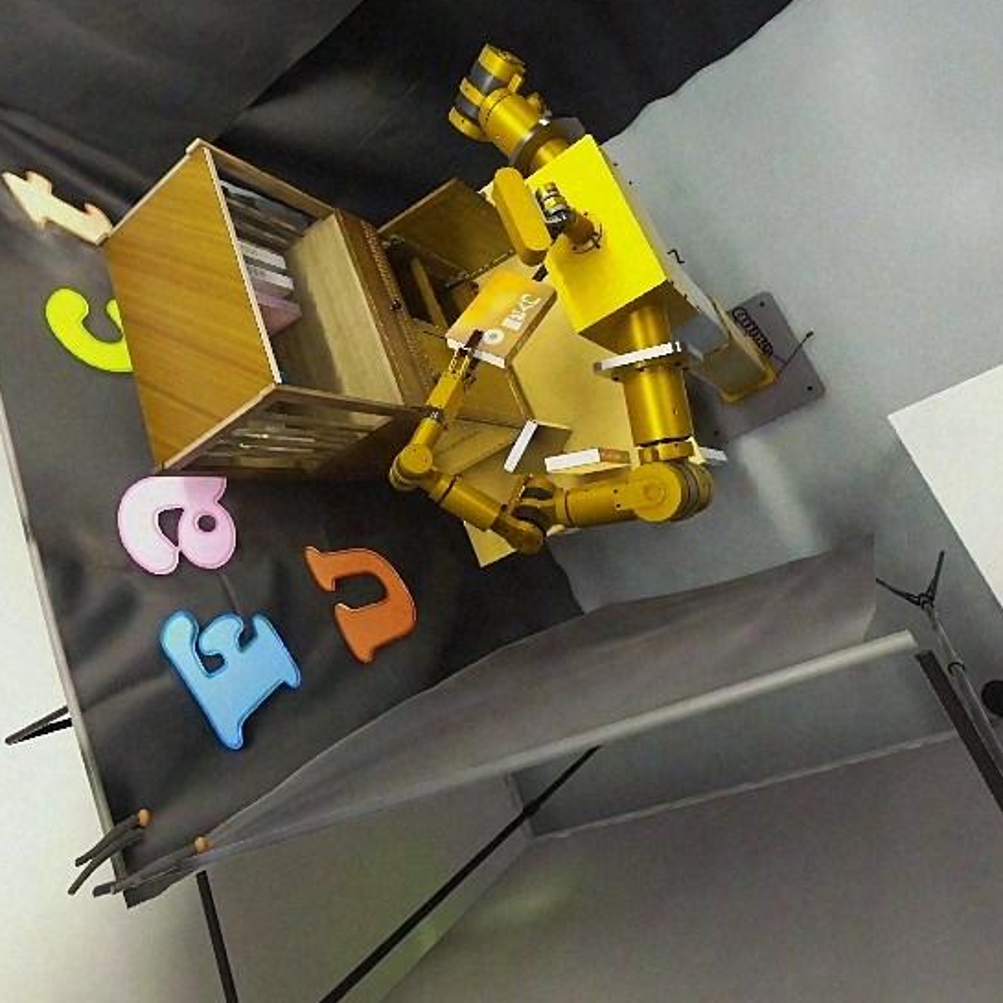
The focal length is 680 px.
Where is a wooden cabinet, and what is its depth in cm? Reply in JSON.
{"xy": [218, 356], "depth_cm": 125.8}
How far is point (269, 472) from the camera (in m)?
1.525
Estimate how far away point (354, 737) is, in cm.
129.9
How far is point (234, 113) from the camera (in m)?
2.000
